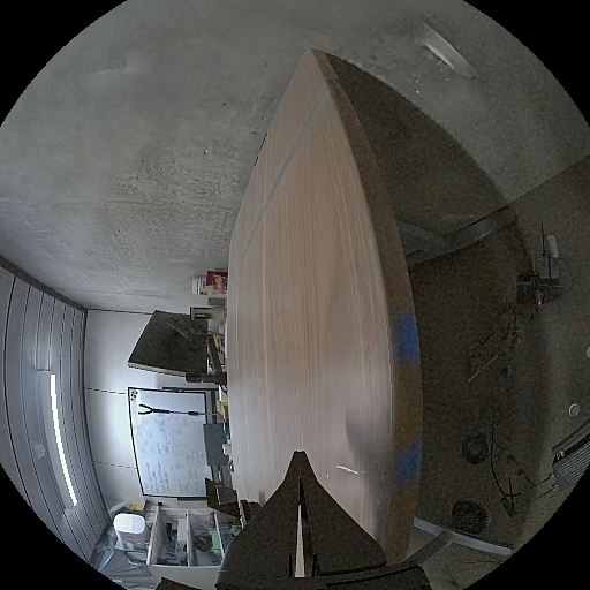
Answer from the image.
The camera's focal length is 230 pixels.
### What is the Euclidean distance between the spot at pixel column 496, row 160 and the spot at pixel column 469, row 341?
(A) 128.9 cm
(B) 68.9 cm
(B) 68.9 cm

### What's the 3D distance the spot at pixel column 340, row 483 to the spot at pixel column 182, row 318?
(A) 141.4 cm
(B) 79.8 cm
(A) 141.4 cm

### Tell me if the spot at pixel column 182, row 318 is farther away than the spot at pixel column 496, row 160.
(A) Yes
(B) No
(A) Yes

### What's the distance to the spot at pixel column 219, row 167 from the camera position?
(A) 30.0 cm
(B) 52.5 cm
(B) 52.5 cm

### Which is closer: the spot at pixel column 307, row 87, the spot at pixel column 122, row 196?
(A) the spot at pixel column 122, row 196
(B) the spot at pixel column 307, row 87
(B) the spot at pixel column 307, row 87

